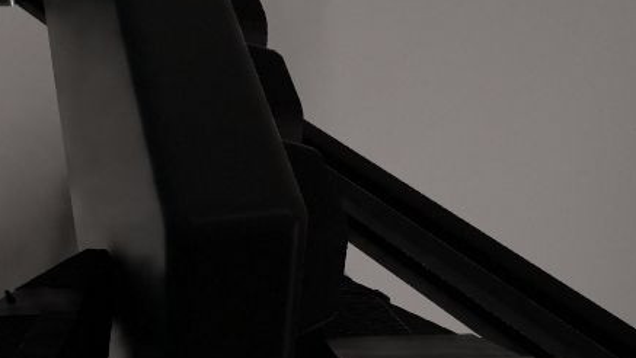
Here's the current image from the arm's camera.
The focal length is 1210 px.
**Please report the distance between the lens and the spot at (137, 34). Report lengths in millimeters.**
Estimated at 117 millimeters.

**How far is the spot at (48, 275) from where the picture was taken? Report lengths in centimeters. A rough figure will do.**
Looks like 15 centimeters.

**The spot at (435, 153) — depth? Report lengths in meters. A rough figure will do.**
The depth is 2.15 meters.

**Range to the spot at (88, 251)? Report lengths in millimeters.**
Approximately 168 millimeters.

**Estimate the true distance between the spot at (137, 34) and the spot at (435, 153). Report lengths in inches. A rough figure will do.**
Around 81 inches, point to point.

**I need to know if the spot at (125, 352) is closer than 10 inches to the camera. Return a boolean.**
True

